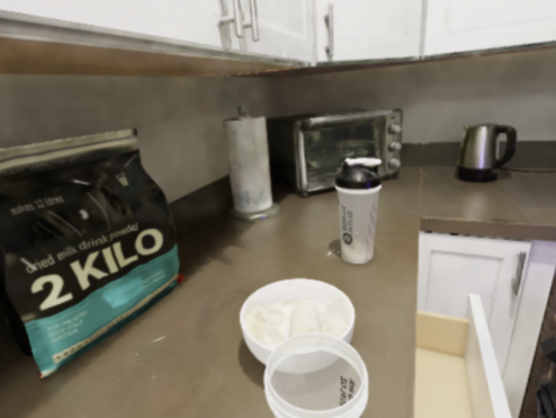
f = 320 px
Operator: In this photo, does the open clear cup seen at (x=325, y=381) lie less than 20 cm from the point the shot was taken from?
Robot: no
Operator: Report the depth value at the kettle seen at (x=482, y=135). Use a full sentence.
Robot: The image puts the kettle seen at (x=482, y=135) at a depth of 112.3 cm.
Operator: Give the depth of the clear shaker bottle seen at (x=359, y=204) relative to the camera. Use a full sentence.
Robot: Measured from the camera, the clear shaker bottle seen at (x=359, y=204) is 64.3 cm away.
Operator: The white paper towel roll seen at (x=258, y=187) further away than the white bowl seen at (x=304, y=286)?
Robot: yes
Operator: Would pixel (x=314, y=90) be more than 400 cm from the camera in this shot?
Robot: no
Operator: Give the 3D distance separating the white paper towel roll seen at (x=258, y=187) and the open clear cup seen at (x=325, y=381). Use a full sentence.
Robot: The white paper towel roll seen at (x=258, y=187) and the open clear cup seen at (x=325, y=381) sit about 68.9 cm from each other.
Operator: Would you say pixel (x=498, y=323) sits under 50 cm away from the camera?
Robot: no
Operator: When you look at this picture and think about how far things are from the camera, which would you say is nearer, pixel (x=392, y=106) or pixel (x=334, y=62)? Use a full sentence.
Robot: Out of pixel (x=392, y=106) and pixel (x=334, y=62), closest to the camera is pixel (x=334, y=62).
